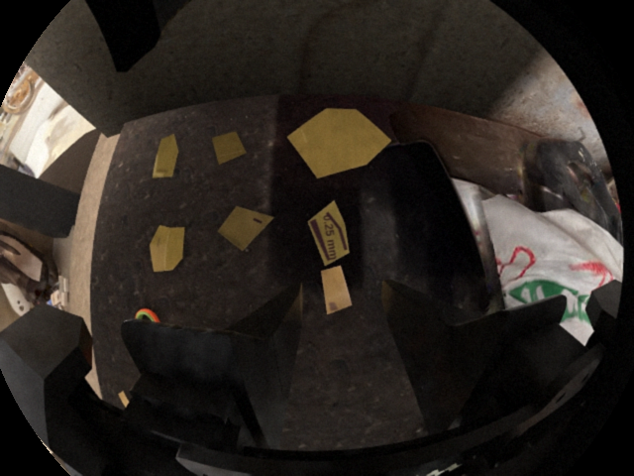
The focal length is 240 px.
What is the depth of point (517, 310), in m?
0.035
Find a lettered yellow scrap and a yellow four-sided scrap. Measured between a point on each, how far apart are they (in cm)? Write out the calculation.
Lettered yellow scrap: pixel (333, 248), depth ≈ 16.3 cm
Yellow four-sided scrap: pixel (238, 226), depth ≈ 16.5 cm
Difference in the image plane ≈ 7.0 cm
Depth difference = 16.5 - 16.3 = 0.2 cm
Total distance = √(difference in the image plane² + depth difference²) = √(7.0² + 0.2²) = 7.0 cm
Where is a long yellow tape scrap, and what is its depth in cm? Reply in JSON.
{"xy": [167, 152], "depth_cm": 17.8}
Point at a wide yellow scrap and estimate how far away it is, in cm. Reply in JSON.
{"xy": [336, 151], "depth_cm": 17.7}
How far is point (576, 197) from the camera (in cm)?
14.6
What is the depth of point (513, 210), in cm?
11.2
